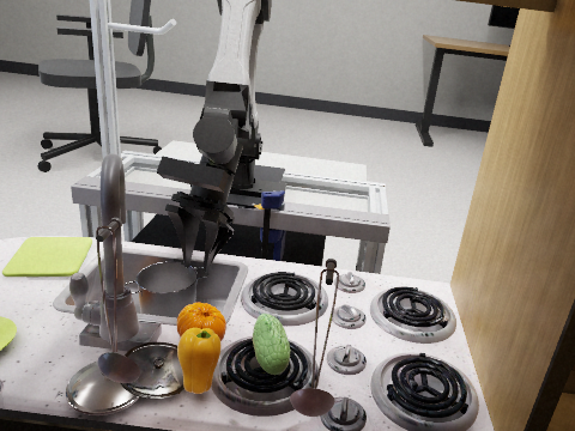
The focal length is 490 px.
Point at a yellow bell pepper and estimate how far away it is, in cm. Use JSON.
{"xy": [195, 378], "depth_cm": 54.4}
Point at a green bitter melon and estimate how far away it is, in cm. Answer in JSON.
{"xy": [270, 347], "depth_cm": 56.7}
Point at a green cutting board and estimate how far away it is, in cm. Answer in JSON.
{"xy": [43, 252], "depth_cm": 78.5}
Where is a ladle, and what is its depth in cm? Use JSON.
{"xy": [310, 404], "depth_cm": 49.2}
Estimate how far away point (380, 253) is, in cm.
104.4
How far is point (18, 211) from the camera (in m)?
2.019
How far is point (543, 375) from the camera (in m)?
0.462
